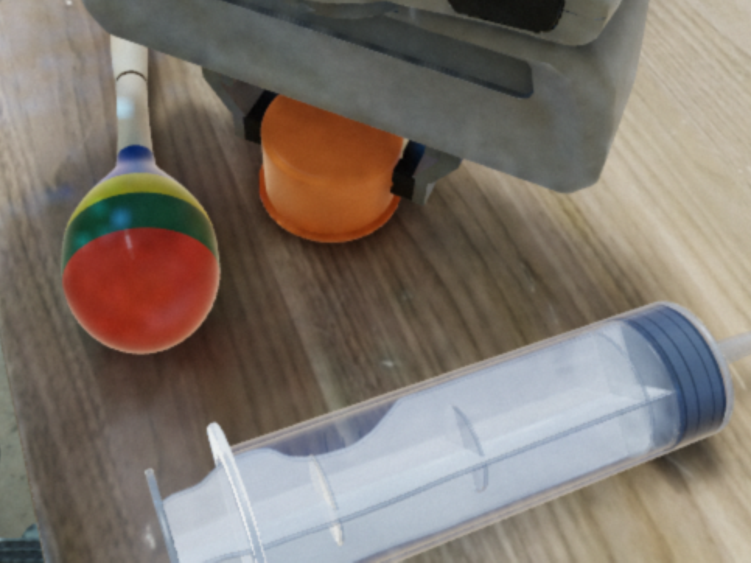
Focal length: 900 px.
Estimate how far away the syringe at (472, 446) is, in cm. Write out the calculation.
Actual size ~ 18.5 cm
Edges: (161, 531), (732, 376)
Size in pixels = sqrt((732 - 161)**2 + (531 - 376)**2) = 592 px
Depth = focal length * actual size / size in pixels = 900 * 18.5 / 592 = 28.1 cm
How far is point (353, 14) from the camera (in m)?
0.27
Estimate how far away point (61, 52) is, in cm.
43.6
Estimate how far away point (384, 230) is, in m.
0.37
